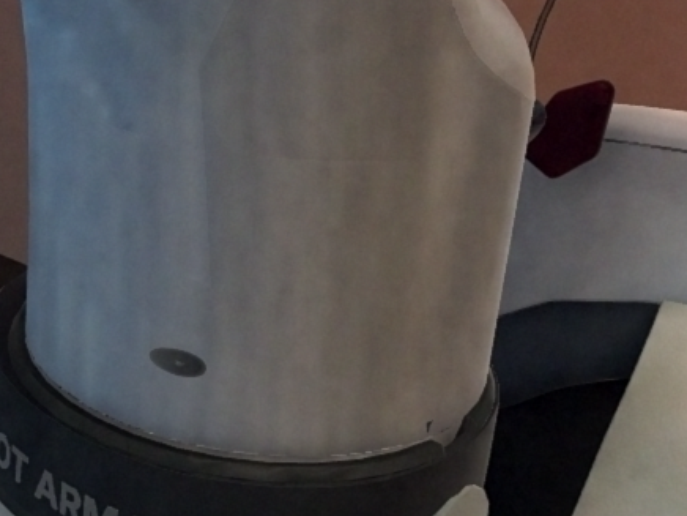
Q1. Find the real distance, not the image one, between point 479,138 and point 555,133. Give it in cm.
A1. 14.8 centimetres

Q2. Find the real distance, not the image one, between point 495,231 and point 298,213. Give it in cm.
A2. 5.1 centimetres

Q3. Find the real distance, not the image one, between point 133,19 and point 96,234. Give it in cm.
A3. 4.9 centimetres

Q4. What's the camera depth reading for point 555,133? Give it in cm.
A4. 41.0 centimetres

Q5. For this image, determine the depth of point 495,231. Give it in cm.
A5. 28.6 centimetres

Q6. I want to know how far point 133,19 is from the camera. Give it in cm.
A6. 23.9 centimetres

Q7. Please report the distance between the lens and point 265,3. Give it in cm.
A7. 23.3 centimetres

